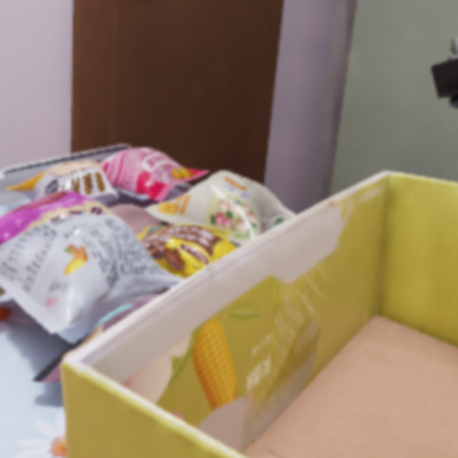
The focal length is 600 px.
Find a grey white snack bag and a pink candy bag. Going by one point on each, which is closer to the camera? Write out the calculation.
Grey white snack bag: at (64, 295), depth ≈ 37.0 cm
Pink candy bag: at (125, 171), depth ≈ 65.9 cm
Compare the depths: 37.0 < 65.9
Answer: grey white snack bag
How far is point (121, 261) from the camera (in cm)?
41.0
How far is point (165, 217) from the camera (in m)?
0.563
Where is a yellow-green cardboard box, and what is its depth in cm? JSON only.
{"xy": [450, 263], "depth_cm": 42.8}
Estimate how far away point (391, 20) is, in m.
1.719
